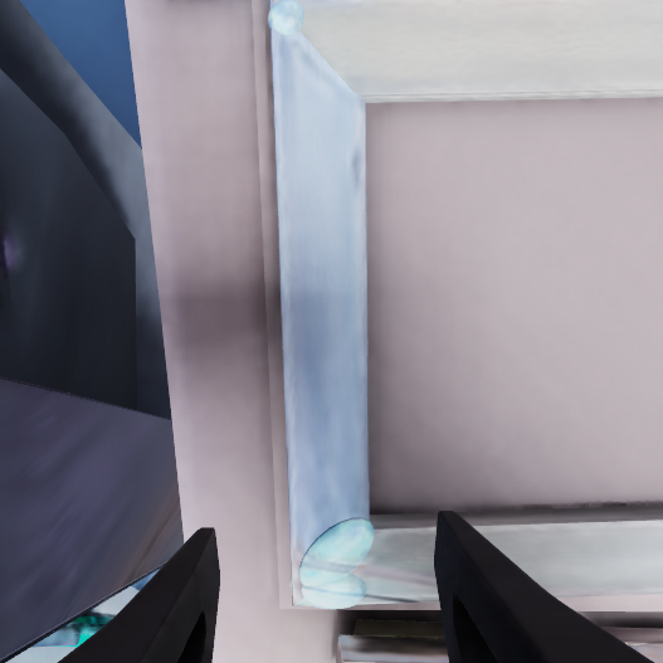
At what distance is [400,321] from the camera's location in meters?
0.196

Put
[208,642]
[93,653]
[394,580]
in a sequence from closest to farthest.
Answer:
[93,653]
[208,642]
[394,580]

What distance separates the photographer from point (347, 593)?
0.199 metres

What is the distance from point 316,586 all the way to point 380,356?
3.30 inches

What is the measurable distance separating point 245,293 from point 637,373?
0.139 metres

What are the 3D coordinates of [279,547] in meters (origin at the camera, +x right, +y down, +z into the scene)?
(-0.019, 0.081, 0.212)

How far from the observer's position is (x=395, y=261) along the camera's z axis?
192mm

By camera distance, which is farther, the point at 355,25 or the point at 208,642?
the point at 355,25

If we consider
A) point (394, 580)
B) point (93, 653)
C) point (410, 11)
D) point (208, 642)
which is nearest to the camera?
point (93, 653)

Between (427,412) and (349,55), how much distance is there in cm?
11.8

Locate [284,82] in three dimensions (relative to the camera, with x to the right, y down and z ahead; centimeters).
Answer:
(-1.4, -7.5, 17.2)

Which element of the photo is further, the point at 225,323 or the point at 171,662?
the point at 225,323

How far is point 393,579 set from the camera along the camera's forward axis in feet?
0.658

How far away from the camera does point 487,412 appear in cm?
20.2

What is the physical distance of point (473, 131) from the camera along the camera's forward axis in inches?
7.32

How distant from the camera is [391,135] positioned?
18.5 centimetres

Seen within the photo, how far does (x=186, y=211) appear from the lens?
0.637ft

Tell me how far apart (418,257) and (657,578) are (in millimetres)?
141

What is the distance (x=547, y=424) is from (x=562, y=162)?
0.292 feet

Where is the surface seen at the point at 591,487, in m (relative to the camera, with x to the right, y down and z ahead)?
(0.094, 0.056, 0.207)

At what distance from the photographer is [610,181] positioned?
0.190 meters

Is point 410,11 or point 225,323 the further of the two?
point 225,323

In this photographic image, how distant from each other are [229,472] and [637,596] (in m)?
0.161
